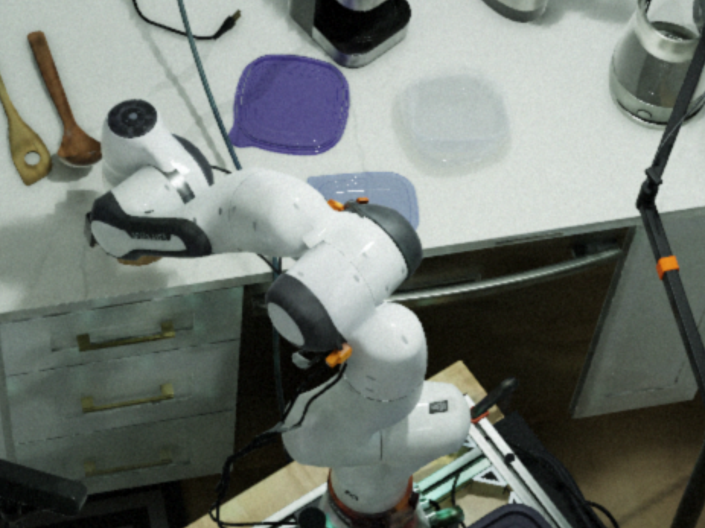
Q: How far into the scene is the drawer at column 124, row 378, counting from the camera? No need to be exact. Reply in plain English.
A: 14 feet.
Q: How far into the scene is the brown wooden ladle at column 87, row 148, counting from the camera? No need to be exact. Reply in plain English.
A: 13 feet.
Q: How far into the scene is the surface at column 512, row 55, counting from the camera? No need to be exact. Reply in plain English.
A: 14 feet.
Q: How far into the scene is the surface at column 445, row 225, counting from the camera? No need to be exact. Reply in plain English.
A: 13 feet.
